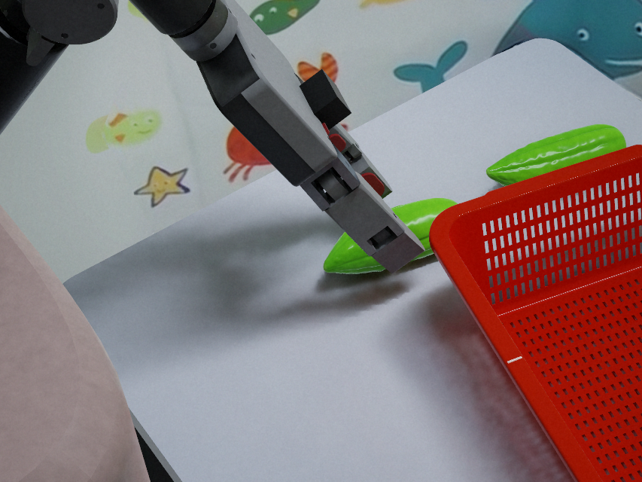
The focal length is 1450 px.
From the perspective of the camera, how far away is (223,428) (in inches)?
46.21

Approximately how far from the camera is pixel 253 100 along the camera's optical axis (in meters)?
1.041

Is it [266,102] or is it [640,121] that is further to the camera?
[640,121]

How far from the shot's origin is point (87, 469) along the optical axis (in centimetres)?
46.7

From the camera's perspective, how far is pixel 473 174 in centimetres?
136.1

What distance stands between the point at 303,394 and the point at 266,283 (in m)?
0.133

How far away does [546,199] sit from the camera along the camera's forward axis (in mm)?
1187

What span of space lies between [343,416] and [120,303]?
0.242 meters

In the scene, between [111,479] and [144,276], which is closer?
[111,479]

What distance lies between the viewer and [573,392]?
1.159 meters

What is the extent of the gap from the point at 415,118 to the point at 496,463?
16.68 inches

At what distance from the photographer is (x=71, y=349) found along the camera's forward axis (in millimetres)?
494

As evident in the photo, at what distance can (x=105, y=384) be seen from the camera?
491 millimetres

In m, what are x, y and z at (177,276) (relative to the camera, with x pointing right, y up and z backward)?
(-0.128, -0.032, -1.302)

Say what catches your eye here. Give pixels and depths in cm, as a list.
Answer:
- red plastic basket (454, 244): 116.7 cm

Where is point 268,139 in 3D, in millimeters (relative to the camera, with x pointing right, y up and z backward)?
(-39, 75, -1068)

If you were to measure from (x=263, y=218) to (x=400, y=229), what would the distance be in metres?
0.203
